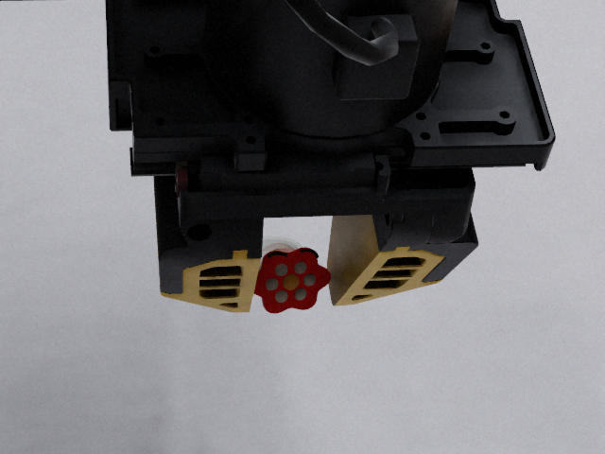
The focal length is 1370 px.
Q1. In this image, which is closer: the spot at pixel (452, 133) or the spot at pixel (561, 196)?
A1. spot at pixel (452, 133)

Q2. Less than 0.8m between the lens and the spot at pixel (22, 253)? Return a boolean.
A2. true

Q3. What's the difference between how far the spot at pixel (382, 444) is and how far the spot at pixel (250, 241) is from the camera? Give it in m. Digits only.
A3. 0.117

